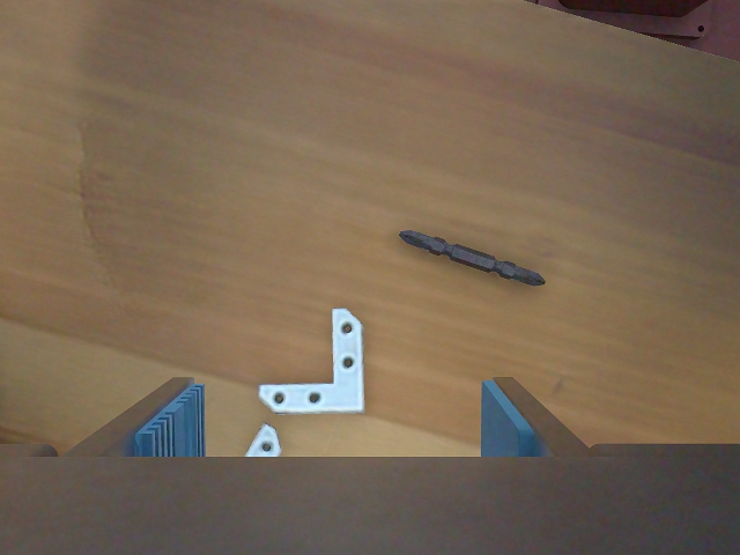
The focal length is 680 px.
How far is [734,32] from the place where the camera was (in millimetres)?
693

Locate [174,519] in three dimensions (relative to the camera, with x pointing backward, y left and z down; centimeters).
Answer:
(-7.0, 2.0, 2.5)

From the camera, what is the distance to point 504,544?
0.065m

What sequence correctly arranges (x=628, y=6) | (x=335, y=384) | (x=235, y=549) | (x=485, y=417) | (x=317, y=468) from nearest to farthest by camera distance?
(x=235, y=549), (x=317, y=468), (x=485, y=417), (x=335, y=384), (x=628, y=6)

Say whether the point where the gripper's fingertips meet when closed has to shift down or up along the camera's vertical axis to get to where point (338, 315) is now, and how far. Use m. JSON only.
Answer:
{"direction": "up", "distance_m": 0.022}

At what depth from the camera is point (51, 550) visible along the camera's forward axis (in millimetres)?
63

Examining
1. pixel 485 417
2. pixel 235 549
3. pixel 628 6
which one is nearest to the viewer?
pixel 235 549

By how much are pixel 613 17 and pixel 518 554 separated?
71.7 centimetres

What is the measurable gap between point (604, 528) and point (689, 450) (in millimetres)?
41

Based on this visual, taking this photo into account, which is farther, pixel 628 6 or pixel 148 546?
pixel 628 6

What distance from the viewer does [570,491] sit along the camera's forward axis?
0.253ft

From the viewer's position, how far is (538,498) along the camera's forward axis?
75mm

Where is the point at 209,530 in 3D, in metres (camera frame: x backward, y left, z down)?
(-0.068, 0.016, 0.025)

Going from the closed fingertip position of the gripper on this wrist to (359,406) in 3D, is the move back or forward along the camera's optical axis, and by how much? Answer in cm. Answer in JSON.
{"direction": "forward", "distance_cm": 10.8}

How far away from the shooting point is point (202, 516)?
71mm

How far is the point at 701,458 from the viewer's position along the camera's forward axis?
0.088m

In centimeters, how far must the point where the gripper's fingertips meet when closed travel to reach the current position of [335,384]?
10.7

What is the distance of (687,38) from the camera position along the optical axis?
0.690 metres

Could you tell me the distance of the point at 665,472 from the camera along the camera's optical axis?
0.274ft

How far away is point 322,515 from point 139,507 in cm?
2.0

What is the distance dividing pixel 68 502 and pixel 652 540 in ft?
0.199

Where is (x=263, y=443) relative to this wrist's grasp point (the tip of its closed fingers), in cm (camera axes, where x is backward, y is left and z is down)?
(-10.8, 3.9, 3.3)

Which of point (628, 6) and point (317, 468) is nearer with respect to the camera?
point (317, 468)

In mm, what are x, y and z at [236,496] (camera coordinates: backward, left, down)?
(-76, 15, 24)

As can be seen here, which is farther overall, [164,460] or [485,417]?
[485,417]
